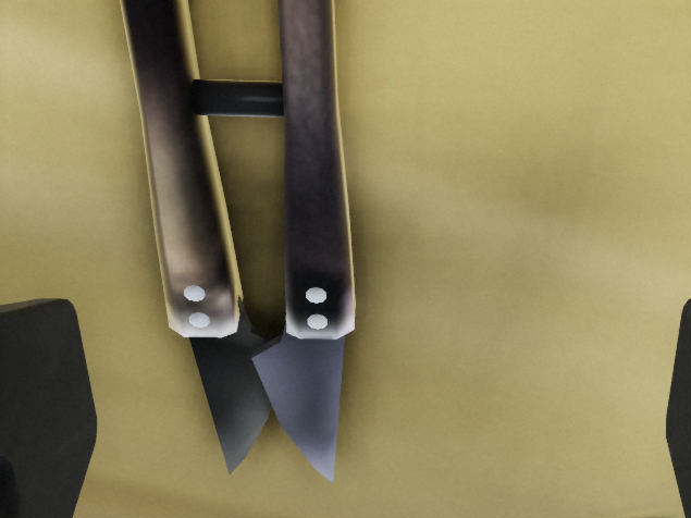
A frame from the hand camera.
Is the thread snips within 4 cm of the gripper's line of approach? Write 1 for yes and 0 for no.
1
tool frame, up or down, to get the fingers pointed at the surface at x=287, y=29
up
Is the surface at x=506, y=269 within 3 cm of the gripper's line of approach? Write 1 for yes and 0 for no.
1
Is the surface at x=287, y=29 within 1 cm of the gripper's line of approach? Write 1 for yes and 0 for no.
0
